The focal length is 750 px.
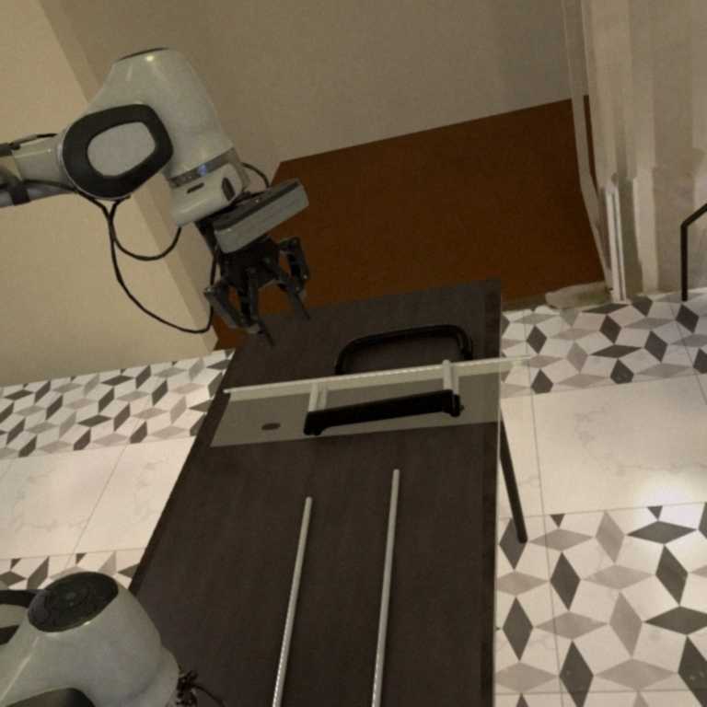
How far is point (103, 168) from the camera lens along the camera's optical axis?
2.570 ft

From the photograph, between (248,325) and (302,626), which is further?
(302,626)

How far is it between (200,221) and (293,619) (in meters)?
0.57

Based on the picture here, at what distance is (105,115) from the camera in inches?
30.70

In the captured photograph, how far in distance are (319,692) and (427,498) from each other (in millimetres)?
337

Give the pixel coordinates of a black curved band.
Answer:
(356, 342)

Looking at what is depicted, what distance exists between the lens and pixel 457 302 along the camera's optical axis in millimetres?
1583

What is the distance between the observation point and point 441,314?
61.60 inches

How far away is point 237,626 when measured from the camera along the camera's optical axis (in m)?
1.08

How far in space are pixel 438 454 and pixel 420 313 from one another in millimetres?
424

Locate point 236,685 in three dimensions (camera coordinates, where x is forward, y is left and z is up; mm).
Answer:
(1009, 158, -447)

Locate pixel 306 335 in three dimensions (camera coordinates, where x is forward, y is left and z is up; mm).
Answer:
(1640, 104, 39)

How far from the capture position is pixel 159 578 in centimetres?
119.7

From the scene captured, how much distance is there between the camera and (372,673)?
0.97 metres

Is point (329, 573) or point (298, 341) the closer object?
point (329, 573)

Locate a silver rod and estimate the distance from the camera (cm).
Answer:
[293, 598], 108.4 cm

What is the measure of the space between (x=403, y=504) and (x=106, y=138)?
699 mm

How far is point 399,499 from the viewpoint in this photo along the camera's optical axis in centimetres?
119.2

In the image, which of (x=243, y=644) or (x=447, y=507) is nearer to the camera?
(x=243, y=644)
